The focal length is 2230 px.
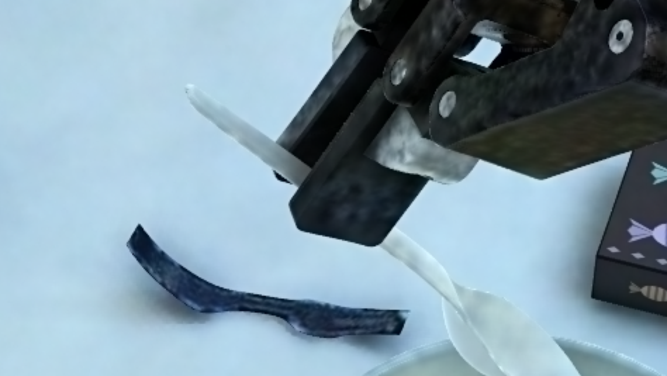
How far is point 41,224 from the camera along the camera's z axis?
75.0cm

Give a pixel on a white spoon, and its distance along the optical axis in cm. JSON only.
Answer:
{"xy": [500, 352], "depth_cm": 53.1}

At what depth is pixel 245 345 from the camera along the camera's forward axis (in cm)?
71.1

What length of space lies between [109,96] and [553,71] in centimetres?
41.6

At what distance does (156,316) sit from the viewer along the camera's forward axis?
72.0 centimetres

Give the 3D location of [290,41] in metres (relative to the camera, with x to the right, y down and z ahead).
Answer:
(-0.016, -0.054, 0.817)

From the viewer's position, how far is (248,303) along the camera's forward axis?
2.367ft

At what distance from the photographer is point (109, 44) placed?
816mm

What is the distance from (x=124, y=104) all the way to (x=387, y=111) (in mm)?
358

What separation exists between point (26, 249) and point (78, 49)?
0.102 metres

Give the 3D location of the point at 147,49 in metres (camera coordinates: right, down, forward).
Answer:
(-0.068, -0.050, 0.814)

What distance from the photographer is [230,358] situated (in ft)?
2.319

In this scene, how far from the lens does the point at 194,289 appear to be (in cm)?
72.0

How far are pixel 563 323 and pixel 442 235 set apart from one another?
0.178 ft

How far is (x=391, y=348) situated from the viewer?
710mm
